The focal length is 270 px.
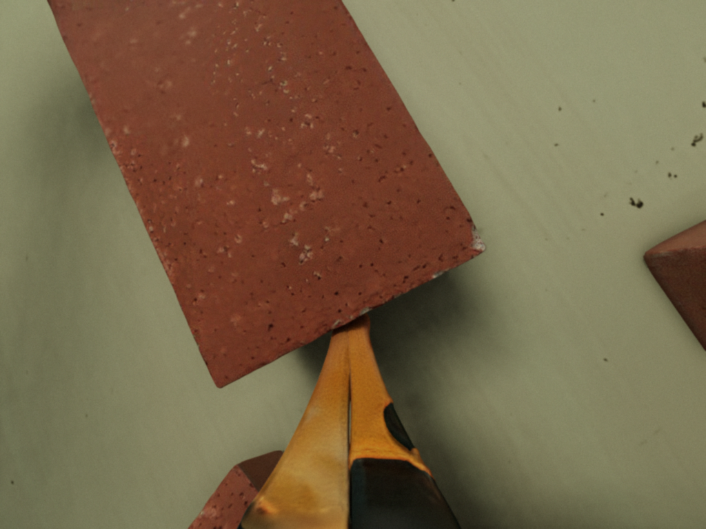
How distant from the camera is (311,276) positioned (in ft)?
0.34

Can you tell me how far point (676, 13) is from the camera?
6.00 inches

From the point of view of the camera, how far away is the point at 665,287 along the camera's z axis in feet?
0.47

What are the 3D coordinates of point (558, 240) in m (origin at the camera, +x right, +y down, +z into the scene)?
(0.120, -0.014, 0.156)

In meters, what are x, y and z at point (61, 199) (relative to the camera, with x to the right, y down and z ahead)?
(-0.238, -0.053, 0.219)

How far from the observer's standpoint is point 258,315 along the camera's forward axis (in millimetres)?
106

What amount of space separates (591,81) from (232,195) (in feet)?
0.69

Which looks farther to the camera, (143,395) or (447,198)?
(143,395)

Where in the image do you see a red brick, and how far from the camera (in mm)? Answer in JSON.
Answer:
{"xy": [240, 158], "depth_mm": 111}

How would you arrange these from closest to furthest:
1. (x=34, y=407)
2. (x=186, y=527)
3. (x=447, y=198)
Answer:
(x=447, y=198), (x=186, y=527), (x=34, y=407)

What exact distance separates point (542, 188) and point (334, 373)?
160 millimetres

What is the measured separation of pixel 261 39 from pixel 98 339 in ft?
0.78

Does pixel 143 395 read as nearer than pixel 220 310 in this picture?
No

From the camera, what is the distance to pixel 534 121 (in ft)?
0.53

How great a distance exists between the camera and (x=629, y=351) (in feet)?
0.48

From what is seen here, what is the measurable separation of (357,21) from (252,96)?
0.13 meters

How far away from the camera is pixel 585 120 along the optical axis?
0.16m

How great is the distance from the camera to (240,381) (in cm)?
18.4
